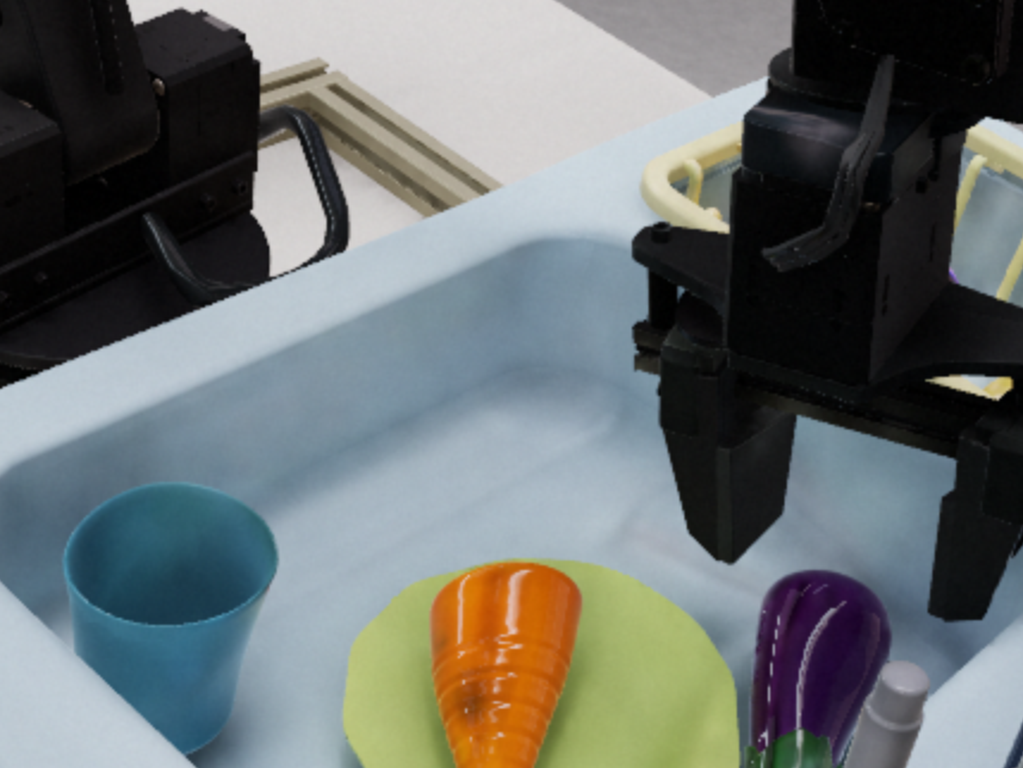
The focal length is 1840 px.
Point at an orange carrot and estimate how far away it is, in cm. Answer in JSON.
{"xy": [478, 640], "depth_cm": 36.7}
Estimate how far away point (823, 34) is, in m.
0.315
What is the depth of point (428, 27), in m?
0.819
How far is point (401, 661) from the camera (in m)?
0.388
